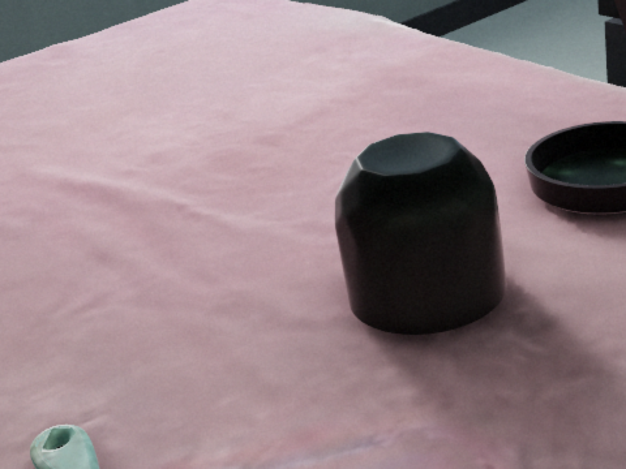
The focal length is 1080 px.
**Question:** distance from the black dice shaker at column 414, row 215 to the spot at pixel column 303, row 424?
**Answer:** about 9.7 centimetres

**Question:** Straight-line distance, the spot at pixel column 148, row 379 to the spot at pixel column 261, row 132?
**Answer:** about 27.5 centimetres

**Question:** distance camera the black dice shaker at column 414, row 215
**Answer:** about 45.0 centimetres

**Question:** From the camera's point of view, is the spot at pixel column 48, row 162 or the spot at pixel column 148, row 379 farther away?
**Answer:** the spot at pixel column 48, row 162

